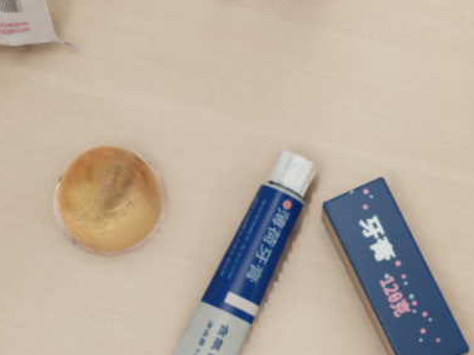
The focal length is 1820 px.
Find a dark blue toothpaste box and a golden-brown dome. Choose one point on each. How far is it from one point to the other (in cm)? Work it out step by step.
Dark blue toothpaste box: at (371, 223), depth ~ 131.3 cm
Golden-brown dome: at (125, 218), depth ~ 129.9 cm
Gap across the image ~ 17.5 cm
Depth gap = 131.3 - 129.9 = 1.4 cm
Total distance = sqrt(gap across the image**2 + depth gap**2) = sqrt(17.5**2 + 1.4**2) = 17.6 cm
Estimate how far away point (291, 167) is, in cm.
132.9
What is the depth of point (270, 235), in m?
1.317
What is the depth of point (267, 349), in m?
1.320
